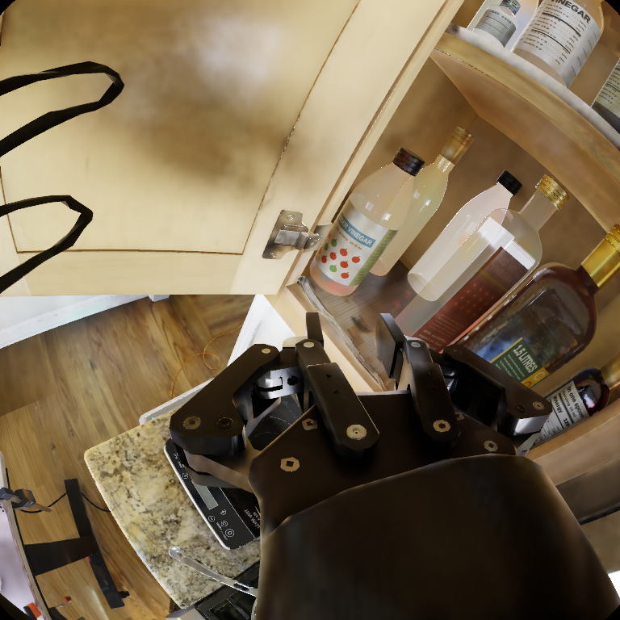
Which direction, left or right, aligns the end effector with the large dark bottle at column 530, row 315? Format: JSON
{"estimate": "right"}
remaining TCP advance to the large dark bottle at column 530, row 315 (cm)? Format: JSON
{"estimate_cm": 1.4}
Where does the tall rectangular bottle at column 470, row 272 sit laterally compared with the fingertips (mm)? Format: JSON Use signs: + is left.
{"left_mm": -122}
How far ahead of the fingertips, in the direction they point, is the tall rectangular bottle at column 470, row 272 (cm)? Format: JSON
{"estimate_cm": 6.9}
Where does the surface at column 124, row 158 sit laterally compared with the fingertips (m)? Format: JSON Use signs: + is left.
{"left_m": 0.147}
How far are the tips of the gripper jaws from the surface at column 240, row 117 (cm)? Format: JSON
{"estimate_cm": 15.6}
